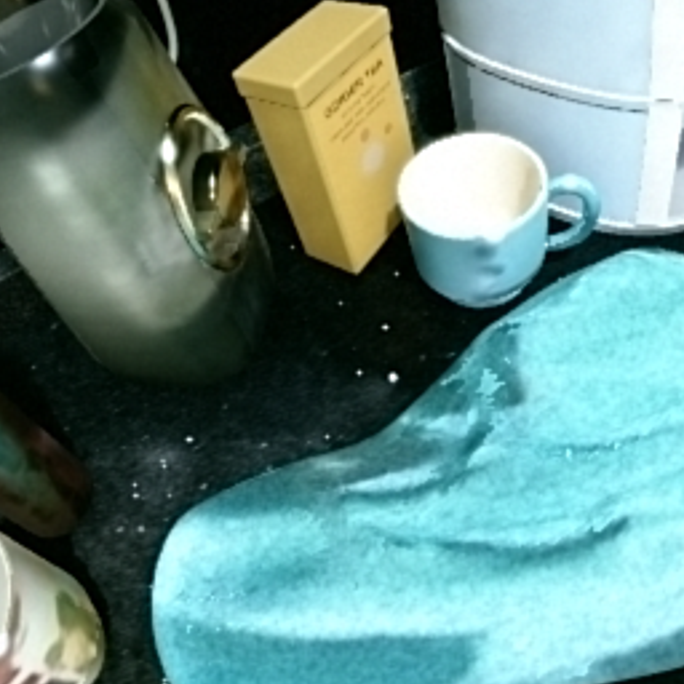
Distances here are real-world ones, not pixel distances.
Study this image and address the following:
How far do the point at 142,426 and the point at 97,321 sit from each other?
0.275 ft

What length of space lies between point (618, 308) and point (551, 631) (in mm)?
185

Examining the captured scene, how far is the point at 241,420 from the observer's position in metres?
0.395

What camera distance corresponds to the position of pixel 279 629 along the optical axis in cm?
30.7

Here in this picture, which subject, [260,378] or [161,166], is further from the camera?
[260,378]

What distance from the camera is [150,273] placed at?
1.063ft

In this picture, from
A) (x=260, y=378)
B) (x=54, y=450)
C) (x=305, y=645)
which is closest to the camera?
(x=305, y=645)

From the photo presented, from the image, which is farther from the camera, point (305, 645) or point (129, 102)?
point (305, 645)

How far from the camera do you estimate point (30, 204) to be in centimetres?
28.4

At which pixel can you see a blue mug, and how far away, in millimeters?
(474,252), 340 millimeters

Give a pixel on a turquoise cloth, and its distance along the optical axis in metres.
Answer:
(533, 541), 0.297 metres

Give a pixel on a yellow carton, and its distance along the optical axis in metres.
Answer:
[300, 116], 0.331 metres

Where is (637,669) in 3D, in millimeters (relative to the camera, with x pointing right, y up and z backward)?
(135, -160, -257)

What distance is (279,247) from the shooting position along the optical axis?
47.4 cm

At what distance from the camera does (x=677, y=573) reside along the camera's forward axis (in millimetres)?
273

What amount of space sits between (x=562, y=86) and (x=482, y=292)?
0.422 ft

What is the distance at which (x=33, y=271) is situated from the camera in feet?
1.086

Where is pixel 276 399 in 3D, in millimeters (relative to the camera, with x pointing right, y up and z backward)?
(-40, -36, -398)

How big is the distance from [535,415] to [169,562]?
216mm

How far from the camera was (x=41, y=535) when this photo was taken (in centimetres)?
36.5
